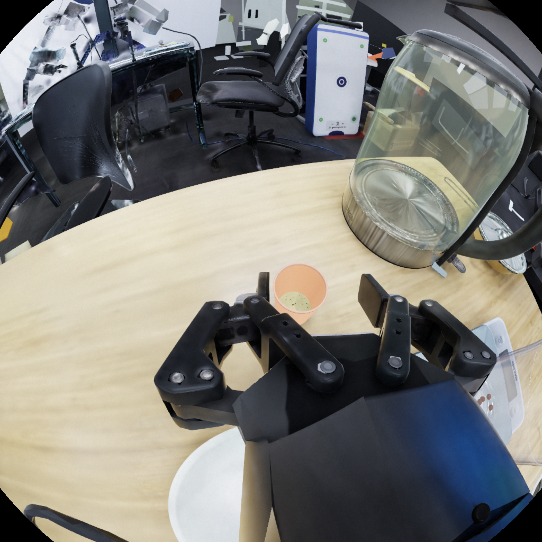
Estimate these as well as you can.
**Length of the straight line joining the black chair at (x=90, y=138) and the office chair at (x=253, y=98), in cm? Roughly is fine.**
The distance is about 81 centimetres.

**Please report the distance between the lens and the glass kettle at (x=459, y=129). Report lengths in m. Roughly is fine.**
0.11 metres, roughly.

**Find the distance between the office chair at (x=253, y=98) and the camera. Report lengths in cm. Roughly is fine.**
Estimated at 98 centimetres.

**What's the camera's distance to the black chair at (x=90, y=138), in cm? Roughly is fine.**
It's about 49 centimetres away.

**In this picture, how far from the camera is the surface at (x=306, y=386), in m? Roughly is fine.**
It's about 0.07 metres away.

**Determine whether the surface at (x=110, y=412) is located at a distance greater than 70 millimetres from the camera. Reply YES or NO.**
YES

